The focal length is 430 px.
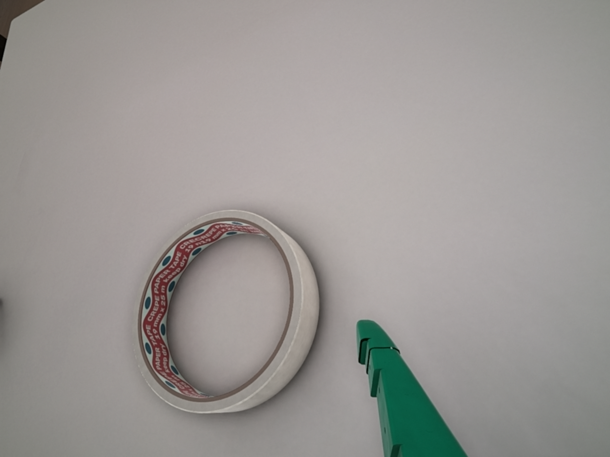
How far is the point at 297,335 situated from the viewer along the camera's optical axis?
0.173m

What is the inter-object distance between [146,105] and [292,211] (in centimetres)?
14.9

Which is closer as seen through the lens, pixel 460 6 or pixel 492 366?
pixel 492 366

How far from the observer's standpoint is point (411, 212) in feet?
0.625

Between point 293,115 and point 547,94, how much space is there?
12.2 cm

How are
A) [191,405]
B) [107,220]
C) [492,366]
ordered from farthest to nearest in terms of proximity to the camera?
[107,220] → [191,405] → [492,366]

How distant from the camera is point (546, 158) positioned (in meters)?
0.175

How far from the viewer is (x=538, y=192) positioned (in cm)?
17.2

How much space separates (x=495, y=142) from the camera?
186 mm

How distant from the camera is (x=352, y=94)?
0.226m

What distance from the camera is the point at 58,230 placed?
0.937ft

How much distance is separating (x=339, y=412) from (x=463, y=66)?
167mm

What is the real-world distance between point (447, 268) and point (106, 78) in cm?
28.7

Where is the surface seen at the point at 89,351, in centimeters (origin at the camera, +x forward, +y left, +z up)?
(23.8, 11.9, -6.8)

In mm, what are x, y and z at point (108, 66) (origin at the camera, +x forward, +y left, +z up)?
(329, 150, 124)

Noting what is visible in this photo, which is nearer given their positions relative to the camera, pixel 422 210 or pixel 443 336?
pixel 443 336

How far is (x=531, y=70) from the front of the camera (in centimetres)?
19.1
